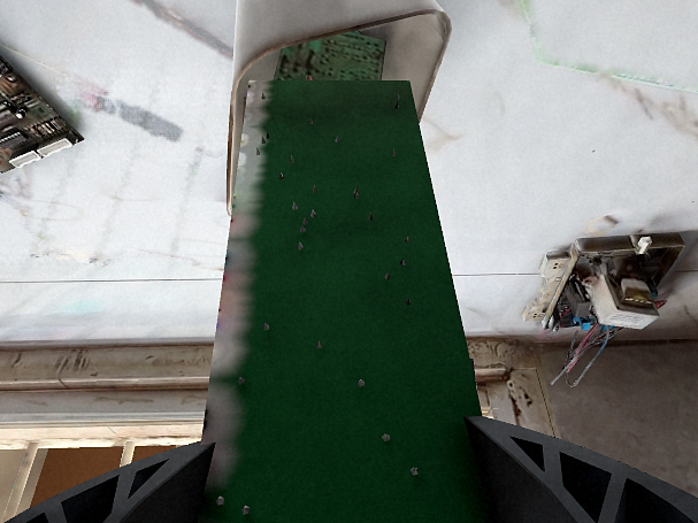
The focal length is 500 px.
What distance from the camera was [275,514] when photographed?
0.332 ft

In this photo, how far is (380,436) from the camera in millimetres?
110

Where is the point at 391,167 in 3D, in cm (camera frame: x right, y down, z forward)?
(1.4, -3.0, 16.1)

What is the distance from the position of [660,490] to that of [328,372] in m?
0.068

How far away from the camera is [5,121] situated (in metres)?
0.286

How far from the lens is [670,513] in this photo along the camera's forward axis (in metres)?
0.073

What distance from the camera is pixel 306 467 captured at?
0.350 feet

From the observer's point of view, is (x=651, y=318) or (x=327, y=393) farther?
(x=651, y=318)

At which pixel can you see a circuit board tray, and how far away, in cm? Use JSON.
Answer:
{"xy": [615, 271], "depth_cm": 40.1}

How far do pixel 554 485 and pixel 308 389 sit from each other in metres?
0.056

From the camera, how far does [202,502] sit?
0.103 meters

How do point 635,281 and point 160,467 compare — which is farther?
point 635,281

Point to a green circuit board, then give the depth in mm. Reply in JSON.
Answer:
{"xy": [373, 375], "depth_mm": 119}

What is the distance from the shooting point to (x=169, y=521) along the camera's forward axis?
0.089 meters

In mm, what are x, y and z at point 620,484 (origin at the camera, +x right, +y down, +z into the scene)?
(42, 35, 78)

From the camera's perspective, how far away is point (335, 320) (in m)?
0.128

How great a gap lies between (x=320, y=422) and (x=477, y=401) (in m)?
0.036

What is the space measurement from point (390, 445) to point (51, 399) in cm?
51.2

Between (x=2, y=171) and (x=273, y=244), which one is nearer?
(x=273, y=244)
